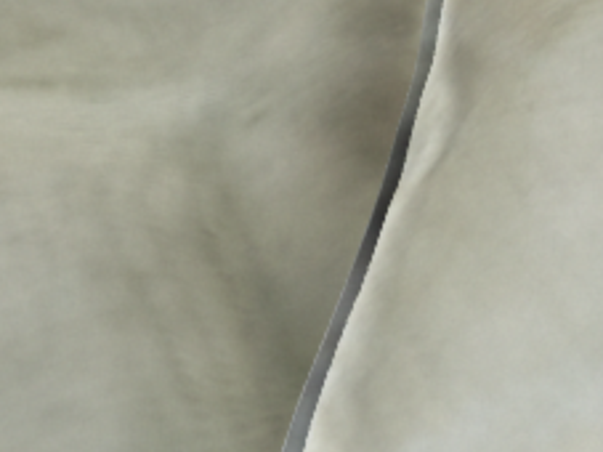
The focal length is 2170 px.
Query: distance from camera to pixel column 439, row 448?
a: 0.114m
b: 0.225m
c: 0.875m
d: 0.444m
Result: b
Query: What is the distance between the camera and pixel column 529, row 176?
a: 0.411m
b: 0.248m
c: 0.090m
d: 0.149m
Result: b
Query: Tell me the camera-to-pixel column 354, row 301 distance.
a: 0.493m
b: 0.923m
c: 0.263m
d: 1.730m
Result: c
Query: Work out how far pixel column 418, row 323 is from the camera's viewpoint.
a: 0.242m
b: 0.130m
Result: a
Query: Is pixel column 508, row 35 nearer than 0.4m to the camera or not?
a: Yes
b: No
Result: a
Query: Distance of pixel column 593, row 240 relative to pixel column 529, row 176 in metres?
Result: 0.017m
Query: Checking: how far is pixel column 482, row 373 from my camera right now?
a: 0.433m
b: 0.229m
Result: b
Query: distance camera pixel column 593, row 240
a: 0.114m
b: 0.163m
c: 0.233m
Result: c
